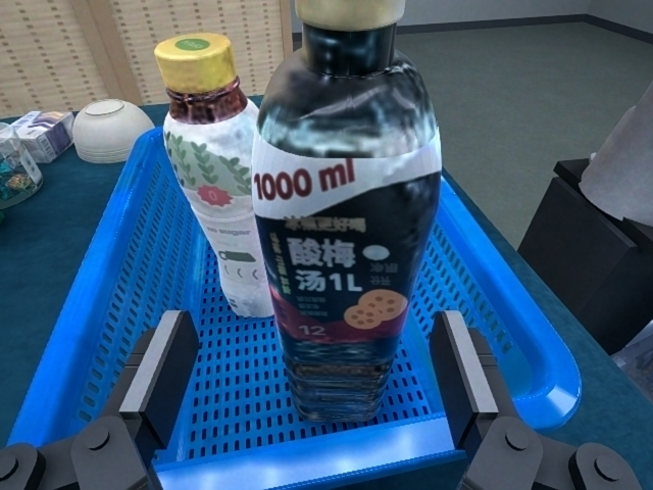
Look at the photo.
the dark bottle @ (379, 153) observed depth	104 mm
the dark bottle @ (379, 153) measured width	59 mm
